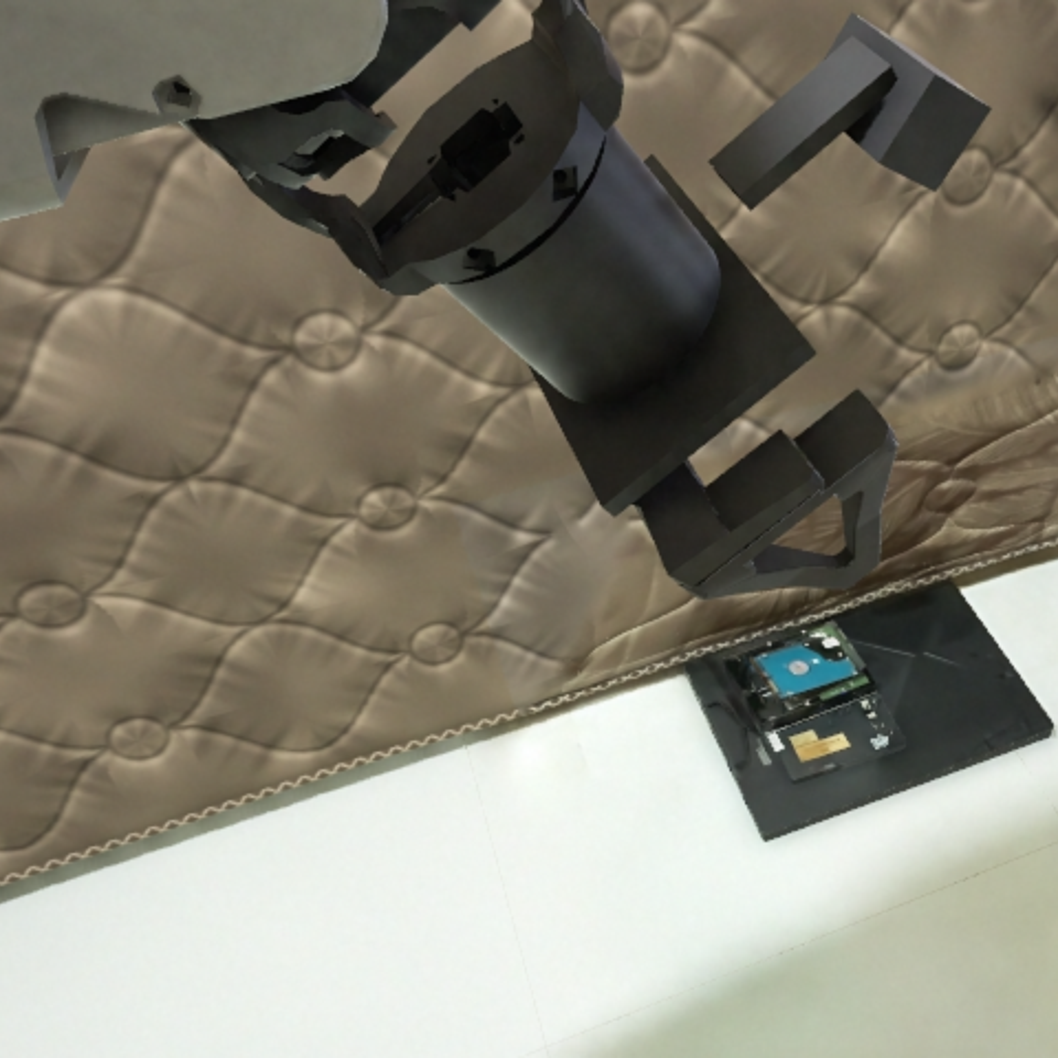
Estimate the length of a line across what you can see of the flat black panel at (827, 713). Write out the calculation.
Actual size ≈ 37.0 cm
Edge pixels: (721, 753), (1001, 650)
Size in pixels = √((1001 − 721)² + (753 − 650)²) = 298 px
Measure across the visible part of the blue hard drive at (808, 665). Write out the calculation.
Actual size ≈ 12.0 cm
Edge pixels: (751, 683), (846, 654)
Size in pixels = √((846 − 751)² + (683 − 654)²) = 99 px
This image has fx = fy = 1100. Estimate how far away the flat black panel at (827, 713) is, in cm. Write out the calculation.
Distance = focal length × actual size ÷ size in pixels = 1100 × 37.0 ÷ 298 = 136.6 cm
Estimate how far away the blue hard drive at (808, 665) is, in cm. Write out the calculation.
Distance = focal length × actual size ÷ size in pixels = 1100 × 12.0 ÷ 99 = 133.3 cm
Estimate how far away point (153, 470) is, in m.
0.980
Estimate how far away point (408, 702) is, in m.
1.243
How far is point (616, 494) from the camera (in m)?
0.275
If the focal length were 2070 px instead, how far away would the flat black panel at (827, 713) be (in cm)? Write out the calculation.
Distance = focal length × actual size ÷ size in pixels = 2070 × 37.0 ÷ 298 = 257.0 cm
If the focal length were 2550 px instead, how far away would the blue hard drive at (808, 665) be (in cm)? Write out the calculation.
Distance = focal length × actual size ÷ size in pixels = 2550 × 12.0 ÷ 99 = 309.1 cm
